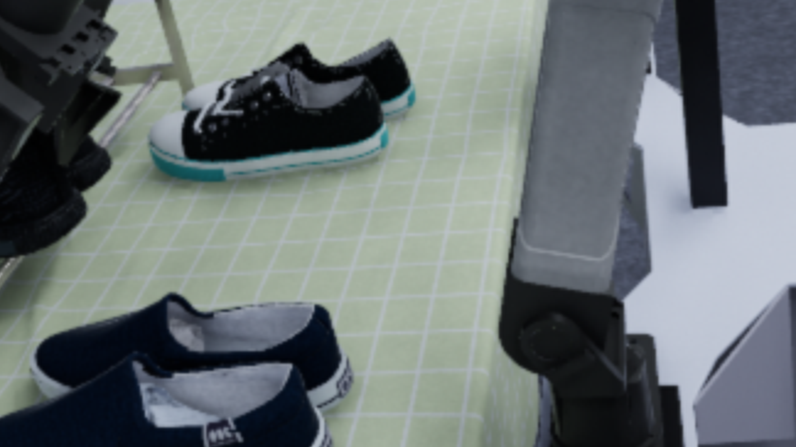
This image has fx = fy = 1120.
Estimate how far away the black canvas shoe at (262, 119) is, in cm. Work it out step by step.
True size ≈ 25.7 cm
Opposite edges: (149, 134), (380, 104)
Apparent size = √((380 − 149)² + (134 − 104)²) = 233 px
Distance = focal length × true size / apparent size = 1120 × 25.7 / 233 = 123.5 cm
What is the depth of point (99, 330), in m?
0.87
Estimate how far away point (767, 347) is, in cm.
83.5
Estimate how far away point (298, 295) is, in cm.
96.6
